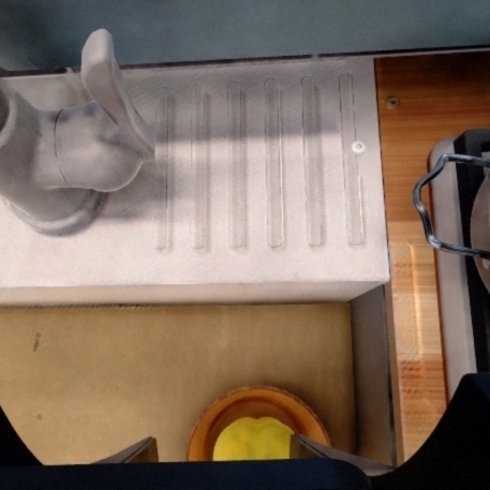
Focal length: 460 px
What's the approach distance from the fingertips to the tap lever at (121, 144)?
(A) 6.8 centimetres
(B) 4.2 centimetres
(A)
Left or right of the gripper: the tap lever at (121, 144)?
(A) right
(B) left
(B)
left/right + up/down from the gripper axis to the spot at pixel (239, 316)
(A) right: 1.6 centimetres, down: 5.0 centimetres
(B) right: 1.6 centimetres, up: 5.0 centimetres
(A)
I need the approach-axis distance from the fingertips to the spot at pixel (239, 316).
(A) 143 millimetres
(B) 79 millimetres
(A)
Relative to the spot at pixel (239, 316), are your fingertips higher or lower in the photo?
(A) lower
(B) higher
(A)
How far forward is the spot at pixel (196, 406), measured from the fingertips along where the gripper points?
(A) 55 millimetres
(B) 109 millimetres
(B)
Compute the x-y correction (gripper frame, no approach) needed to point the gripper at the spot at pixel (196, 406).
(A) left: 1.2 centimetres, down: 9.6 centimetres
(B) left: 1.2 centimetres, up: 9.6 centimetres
(A)
